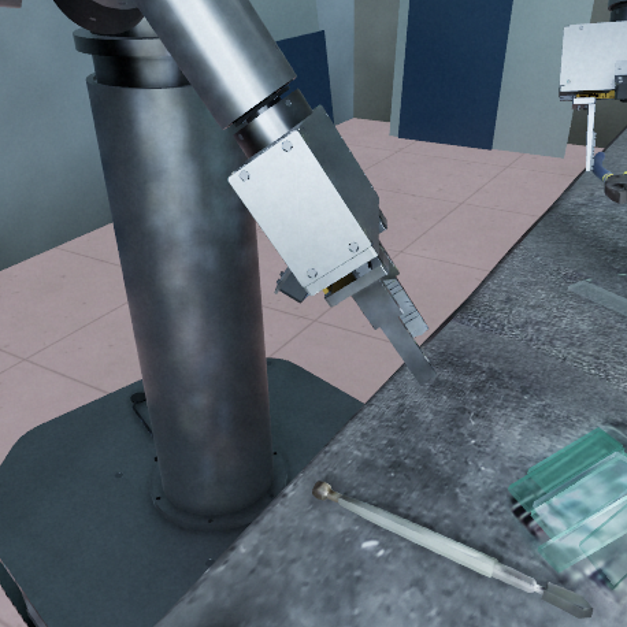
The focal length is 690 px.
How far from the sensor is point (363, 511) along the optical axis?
1.459 ft

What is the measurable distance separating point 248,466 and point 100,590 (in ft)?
0.757

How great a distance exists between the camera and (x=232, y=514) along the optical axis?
2.979ft

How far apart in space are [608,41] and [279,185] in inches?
24.94

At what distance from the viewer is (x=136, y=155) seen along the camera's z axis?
26.91 inches

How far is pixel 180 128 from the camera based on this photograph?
67.0 centimetres

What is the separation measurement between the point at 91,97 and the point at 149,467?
544 mm

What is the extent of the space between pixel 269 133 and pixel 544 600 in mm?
306

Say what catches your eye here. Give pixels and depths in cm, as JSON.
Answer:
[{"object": "clear glass strip", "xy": [596, 296], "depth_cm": 70.9}, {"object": "glass cutter", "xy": [368, 511], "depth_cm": 44.3}]

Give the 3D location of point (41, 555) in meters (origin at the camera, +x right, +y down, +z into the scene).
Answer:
(-0.348, 0.309, 0.870)

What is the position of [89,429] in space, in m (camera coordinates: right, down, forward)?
(-0.359, 0.186, 1.099)

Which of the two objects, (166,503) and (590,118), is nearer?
(590,118)

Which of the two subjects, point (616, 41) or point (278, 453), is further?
point (278, 453)

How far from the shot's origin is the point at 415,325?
47.3cm

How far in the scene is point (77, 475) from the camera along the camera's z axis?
100.2 centimetres

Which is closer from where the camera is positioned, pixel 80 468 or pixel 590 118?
pixel 590 118

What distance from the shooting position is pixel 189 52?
14.66 inches

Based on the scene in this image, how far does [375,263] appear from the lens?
366mm
